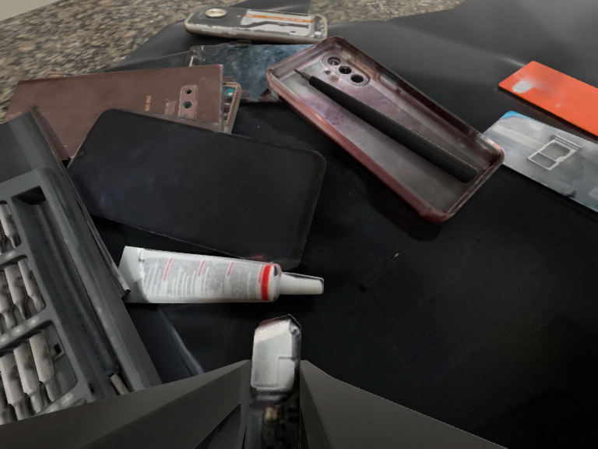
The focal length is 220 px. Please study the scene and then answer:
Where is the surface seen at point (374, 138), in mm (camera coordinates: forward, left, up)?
(158, -55, 63)

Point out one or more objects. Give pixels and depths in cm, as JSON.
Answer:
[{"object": "silver card", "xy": [583, 165], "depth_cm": 14.3}, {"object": "grey screwdriver bit case", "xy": [92, 302], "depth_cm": 9.6}, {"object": "opened phone", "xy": [257, 25], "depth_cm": 22.0}, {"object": "white glue tube", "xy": [155, 272], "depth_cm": 11.4}, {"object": "orange plastic card", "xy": [582, 111], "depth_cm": 17.1}]

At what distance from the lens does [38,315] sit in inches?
3.61

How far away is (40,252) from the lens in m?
0.106

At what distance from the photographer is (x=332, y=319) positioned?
115 mm

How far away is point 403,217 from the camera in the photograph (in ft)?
0.461

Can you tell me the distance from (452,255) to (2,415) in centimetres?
21.4

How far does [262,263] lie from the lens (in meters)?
0.113

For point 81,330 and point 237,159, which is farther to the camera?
point 237,159

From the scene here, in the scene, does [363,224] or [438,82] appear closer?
[363,224]

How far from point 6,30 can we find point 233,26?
0.329 meters

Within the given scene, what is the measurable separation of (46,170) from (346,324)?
18.5cm

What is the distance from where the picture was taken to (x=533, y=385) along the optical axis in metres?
0.100

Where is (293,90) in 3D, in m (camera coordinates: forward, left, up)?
(0.174, 0.004, 0.107)

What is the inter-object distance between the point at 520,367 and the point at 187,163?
0.209 m

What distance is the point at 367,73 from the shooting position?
0.184 m

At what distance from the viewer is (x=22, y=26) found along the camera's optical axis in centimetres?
28.8

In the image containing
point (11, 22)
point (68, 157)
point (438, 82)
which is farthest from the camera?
point (11, 22)
